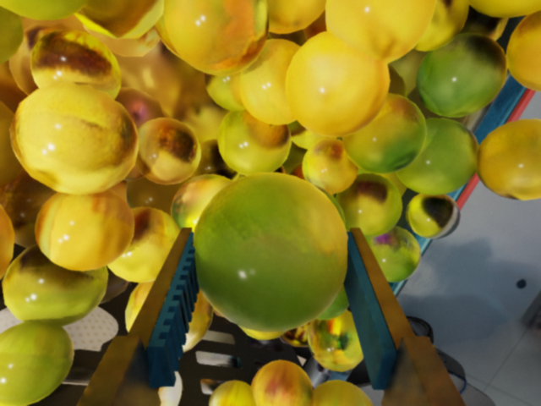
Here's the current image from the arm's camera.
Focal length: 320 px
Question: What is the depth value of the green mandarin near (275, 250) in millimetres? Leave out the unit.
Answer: 91

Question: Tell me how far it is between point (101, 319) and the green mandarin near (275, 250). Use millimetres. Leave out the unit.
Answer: 184

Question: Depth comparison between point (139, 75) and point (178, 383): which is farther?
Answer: point (139, 75)

